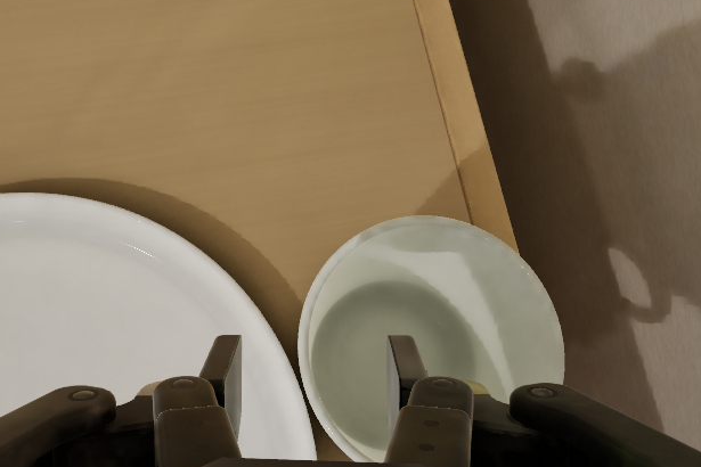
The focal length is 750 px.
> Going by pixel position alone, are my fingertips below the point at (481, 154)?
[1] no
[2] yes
2
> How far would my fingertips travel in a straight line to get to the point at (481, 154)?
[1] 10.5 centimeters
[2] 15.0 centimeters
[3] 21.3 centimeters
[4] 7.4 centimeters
3
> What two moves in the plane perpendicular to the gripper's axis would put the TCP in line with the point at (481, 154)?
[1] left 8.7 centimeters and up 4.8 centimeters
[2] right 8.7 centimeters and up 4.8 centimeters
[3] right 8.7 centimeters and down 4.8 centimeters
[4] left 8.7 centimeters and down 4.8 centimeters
2
